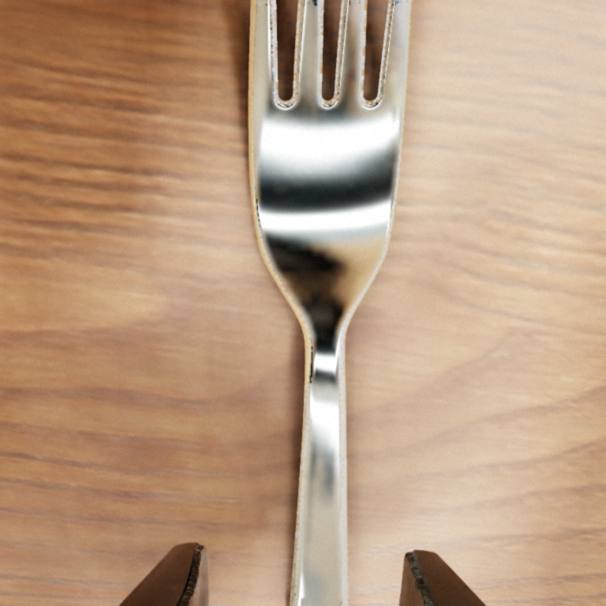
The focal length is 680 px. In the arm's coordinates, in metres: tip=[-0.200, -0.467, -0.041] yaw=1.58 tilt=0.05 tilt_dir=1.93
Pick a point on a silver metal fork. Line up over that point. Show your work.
Silver metal fork: at (313, 207)
Going straight down, the gripper lands at: (295, 428)
Offset right in the image ≈ 0.002 m
Offset up in the image ≈ 0.045 m
Image right, in the arm's axes = (cos(yaw), sin(yaw)) = (cos(1.58), sin(1.58)) = (-0.009, 1.000)
Image up, in the arm's axes = (-sin(yaw), cos(yaw)) = (-1.000, -0.009)
Move = offset right × image right + offset up × image up = 0.002 × (-0.009, 1.000) + 0.045 × (-1.000, -0.009) = (-0.045, 0.002) m
Target = tip + move = (-0.200, -0.467) + (-0.045, 0.002) = (-0.245, -0.465) m
Distance to move = √((-0.045)² + 0.002²) = 0.045 m
Lined up before the move (within 0.02 m)? 0.045 ≥ 0.02, so no
